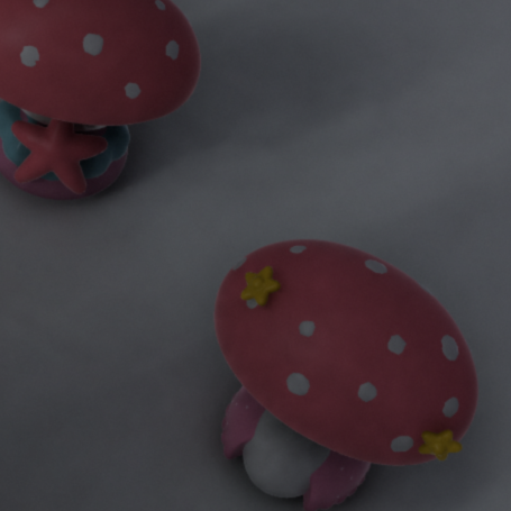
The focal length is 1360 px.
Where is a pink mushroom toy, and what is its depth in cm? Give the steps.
Pixel: (307, 336)
Edges: (239, 379), (474, 364)
Size in the image = sqrt((474 - 239)^2 + (379 - 364)^2) = 235 px
Real size ≈ 4.4 cm
Distance from the camera = focal length * real size / size in the image = 1360 * 4.4 / 235 = 25.5 cm
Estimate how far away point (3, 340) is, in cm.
29.1
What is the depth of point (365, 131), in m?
0.356
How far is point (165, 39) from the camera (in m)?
0.291
